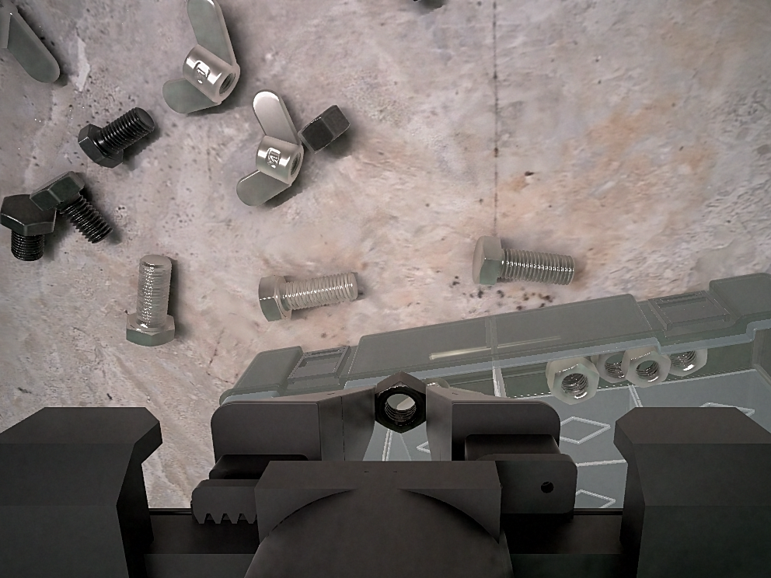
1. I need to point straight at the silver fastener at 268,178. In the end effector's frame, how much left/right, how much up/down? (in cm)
7cm to the left / 9cm up.
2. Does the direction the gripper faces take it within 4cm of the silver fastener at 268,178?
No.
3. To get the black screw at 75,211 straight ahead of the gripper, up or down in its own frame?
Up.
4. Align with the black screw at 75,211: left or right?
Left.
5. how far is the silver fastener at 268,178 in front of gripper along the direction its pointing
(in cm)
6cm.
